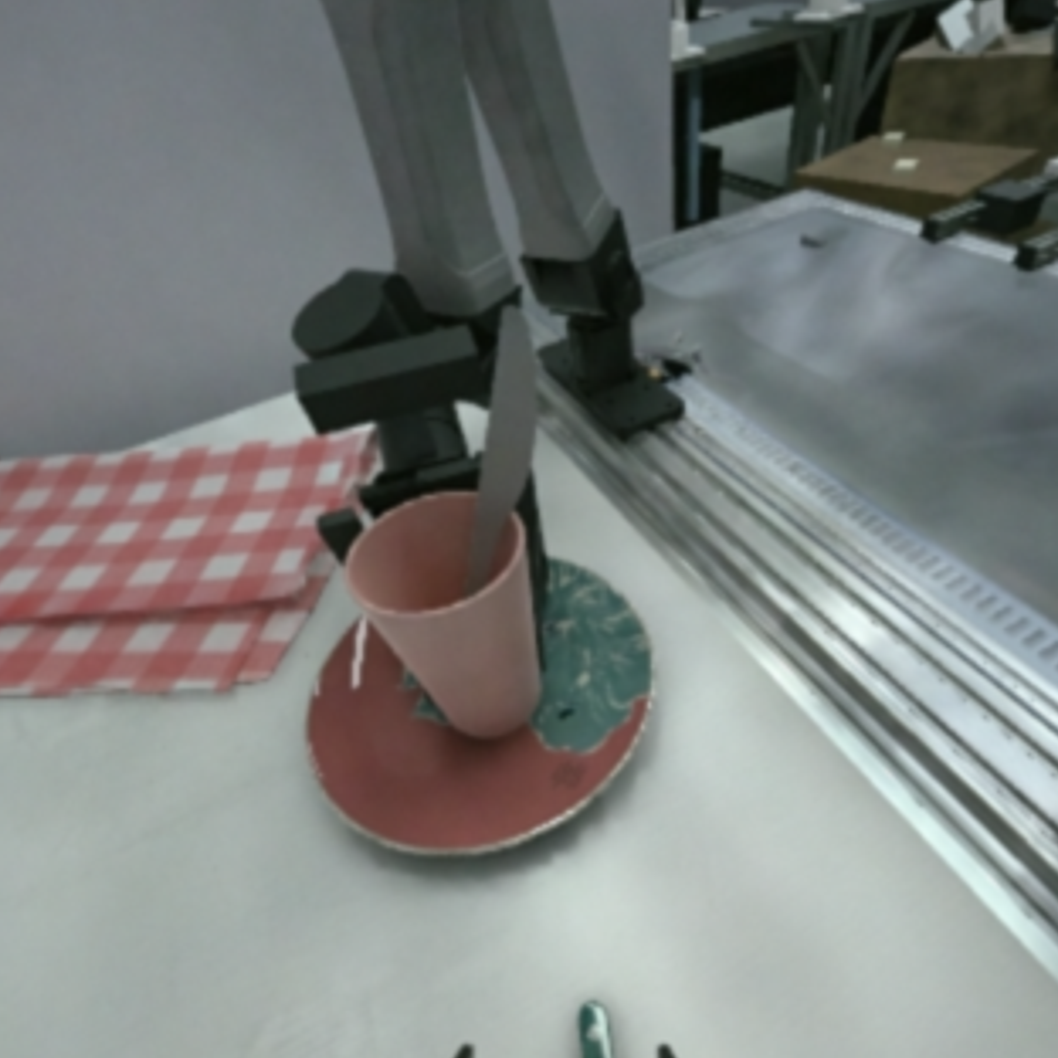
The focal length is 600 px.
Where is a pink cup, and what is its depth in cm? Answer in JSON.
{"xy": [469, 652], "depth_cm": 28.7}
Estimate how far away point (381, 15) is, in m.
0.29
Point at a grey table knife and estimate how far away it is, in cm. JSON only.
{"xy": [513, 435], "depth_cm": 27.0}
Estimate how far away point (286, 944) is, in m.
0.31
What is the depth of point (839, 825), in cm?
31.0
